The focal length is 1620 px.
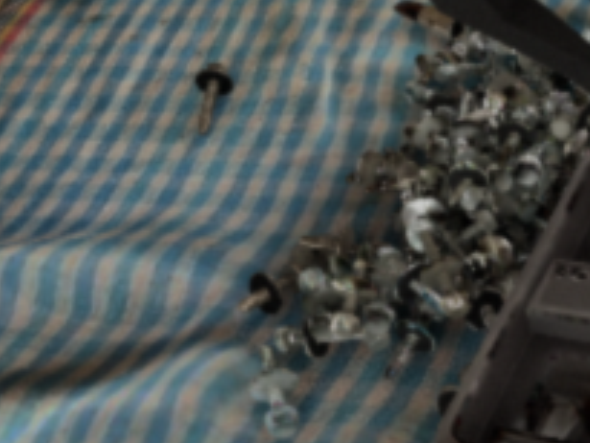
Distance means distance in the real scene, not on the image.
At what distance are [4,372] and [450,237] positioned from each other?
0.150 m

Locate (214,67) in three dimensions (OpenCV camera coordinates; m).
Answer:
(-0.030, -0.057, 0.609)

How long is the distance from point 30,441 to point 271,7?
233 mm

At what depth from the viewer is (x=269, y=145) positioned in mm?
586

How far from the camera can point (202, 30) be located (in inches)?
25.93

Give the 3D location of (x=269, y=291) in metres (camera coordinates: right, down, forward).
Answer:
(-0.008, 0.022, 0.509)

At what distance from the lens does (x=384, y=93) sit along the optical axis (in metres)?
0.593

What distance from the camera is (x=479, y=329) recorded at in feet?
1.593

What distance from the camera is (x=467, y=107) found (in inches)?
21.30

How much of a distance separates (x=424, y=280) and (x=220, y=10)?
0.227 metres

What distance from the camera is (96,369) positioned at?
1.683ft

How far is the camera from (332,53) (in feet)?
2.035

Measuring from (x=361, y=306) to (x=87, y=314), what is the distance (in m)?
0.099

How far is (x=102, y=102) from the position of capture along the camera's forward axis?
633mm

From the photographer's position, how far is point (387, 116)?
0.583m

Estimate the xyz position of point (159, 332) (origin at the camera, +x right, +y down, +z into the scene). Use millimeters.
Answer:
(-43, 35, 523)
